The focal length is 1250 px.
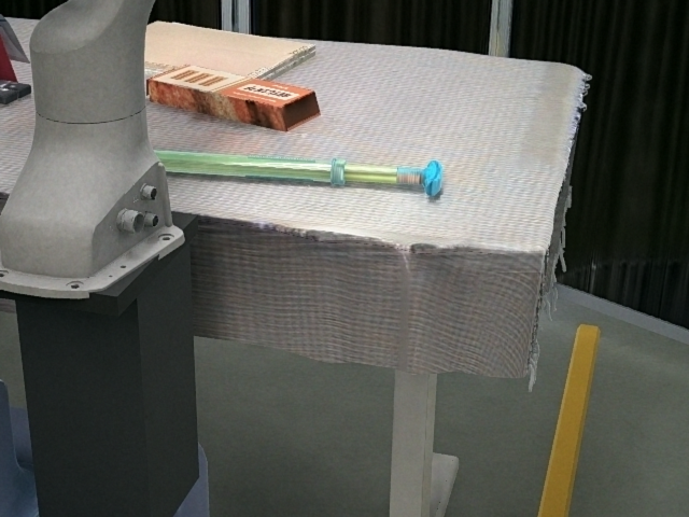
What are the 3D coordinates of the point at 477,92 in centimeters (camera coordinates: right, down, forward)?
(19.3, -24.2, 181.4)

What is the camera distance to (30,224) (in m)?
1.198

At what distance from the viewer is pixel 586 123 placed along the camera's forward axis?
98.51 inches

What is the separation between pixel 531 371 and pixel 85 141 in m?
0.570

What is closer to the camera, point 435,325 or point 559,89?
point 435,325

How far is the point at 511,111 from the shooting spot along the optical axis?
1.739 metres

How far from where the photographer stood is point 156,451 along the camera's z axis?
1.375 metres

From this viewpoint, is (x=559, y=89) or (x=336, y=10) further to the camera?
(x=336, y=10)

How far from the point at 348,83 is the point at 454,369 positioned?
1.890ft

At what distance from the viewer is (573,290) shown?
2.642 m

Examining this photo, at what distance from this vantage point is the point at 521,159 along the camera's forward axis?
1571 mm

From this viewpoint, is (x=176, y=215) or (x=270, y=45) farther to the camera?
(x=270, y=45)

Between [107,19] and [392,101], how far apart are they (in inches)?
25.79

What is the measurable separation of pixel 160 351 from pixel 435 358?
30.9cm

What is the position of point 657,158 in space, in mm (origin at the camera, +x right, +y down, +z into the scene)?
(608, -193, 2428)

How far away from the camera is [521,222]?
1396 mm

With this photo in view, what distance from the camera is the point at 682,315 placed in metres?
2.493
